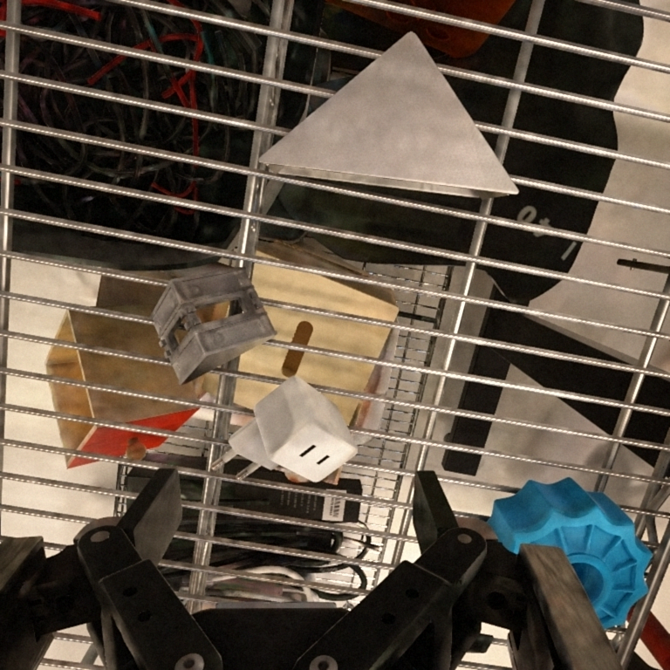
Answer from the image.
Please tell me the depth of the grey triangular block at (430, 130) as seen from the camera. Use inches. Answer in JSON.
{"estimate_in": 7.3}
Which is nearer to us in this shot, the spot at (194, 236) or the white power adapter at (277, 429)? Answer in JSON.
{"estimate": "white power adapter at (277, 429)"}
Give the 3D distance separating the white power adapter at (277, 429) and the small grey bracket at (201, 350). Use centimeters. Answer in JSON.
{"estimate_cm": 4.9}
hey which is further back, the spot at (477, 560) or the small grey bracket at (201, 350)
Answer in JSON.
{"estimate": "small grey bracket at (201, 350)"}
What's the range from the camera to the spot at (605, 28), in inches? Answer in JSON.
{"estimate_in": 20.8}
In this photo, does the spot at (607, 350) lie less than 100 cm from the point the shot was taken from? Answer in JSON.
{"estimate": true}
